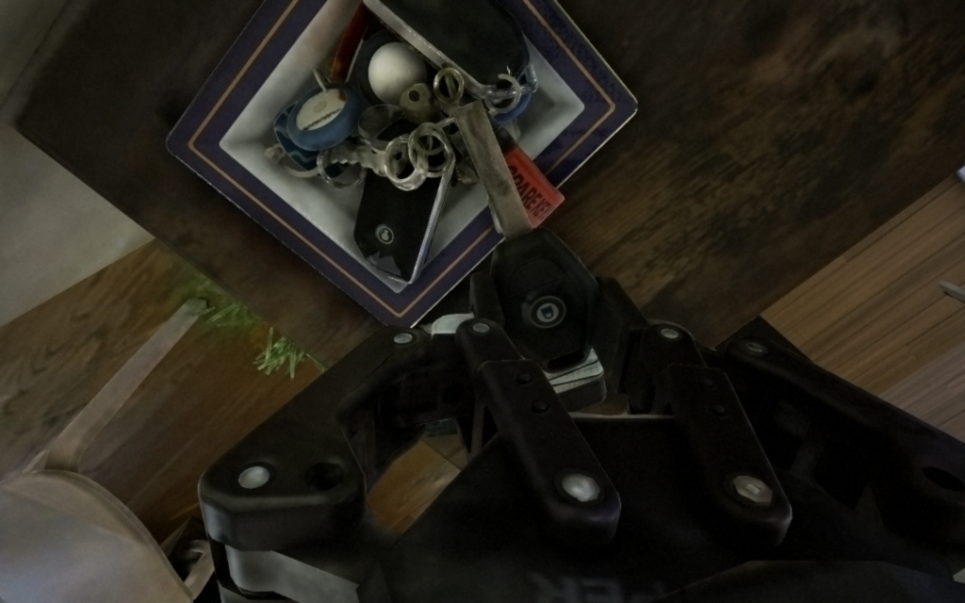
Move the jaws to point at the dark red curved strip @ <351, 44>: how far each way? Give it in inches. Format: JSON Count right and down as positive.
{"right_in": -2.7, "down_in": -3.1}

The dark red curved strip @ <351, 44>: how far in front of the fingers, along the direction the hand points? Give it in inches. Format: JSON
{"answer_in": 3.8}

